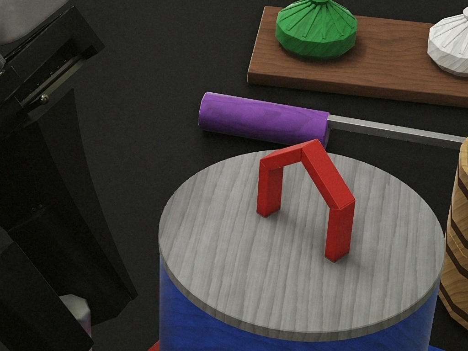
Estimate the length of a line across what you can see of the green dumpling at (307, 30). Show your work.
True size ≈ 4.4 cm
Edges: (275, 30), (356, 30)
Apparent size = 356 - 275 = 81 px
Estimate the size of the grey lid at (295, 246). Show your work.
True size ≈ 8.6 cm
Edges: (167, 274), (436, 217)
Apparent size = sqrt((436 - 167)^2 + (274 - 217)^2) = 275 px
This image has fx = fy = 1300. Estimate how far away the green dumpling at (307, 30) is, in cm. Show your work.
Distance from the camera = focal length * true size / apparent size = 1300 * 4.4 / 81 = 70.6 cm
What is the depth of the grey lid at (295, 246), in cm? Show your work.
Distance from the camera = focal length * true size / apparent size = 1300 * 8.6 / 275 = 40.7 cm
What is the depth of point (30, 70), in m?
0.43
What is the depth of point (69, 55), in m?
0.47
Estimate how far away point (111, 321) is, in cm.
55.0
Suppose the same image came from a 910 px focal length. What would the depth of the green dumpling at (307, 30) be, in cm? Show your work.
Distance from the camera = focal length * true size / apparent size = 910 * 4.4 / 81 = 49.4 cm
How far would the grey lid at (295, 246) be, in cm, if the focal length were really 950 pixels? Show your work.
Distance from the camera = focal length * true size / apparent size = 950 * 8.6 / 275 = 29.7 cm
